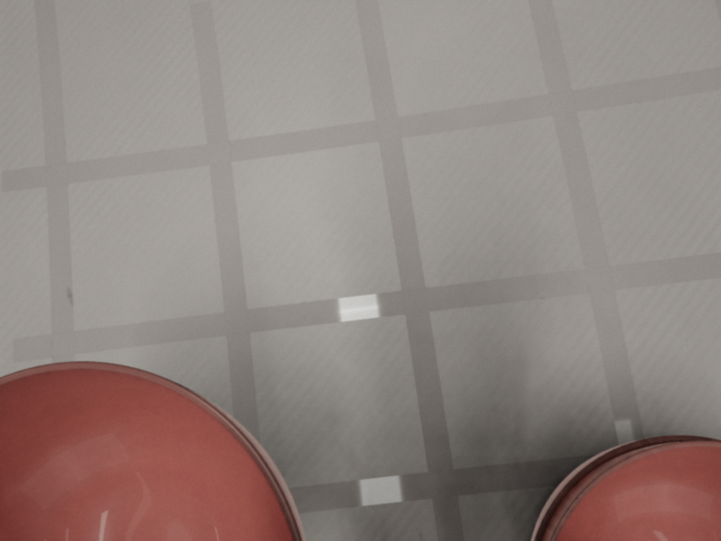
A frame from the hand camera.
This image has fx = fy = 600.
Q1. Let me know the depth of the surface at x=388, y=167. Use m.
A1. 0.306 m

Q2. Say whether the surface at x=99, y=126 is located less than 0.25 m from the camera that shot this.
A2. no

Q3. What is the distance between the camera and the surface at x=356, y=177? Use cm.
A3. 30.7 cm

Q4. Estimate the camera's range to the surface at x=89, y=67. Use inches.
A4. 13.0 in

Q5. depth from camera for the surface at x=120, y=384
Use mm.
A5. 166 mm

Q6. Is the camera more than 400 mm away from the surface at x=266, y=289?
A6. no

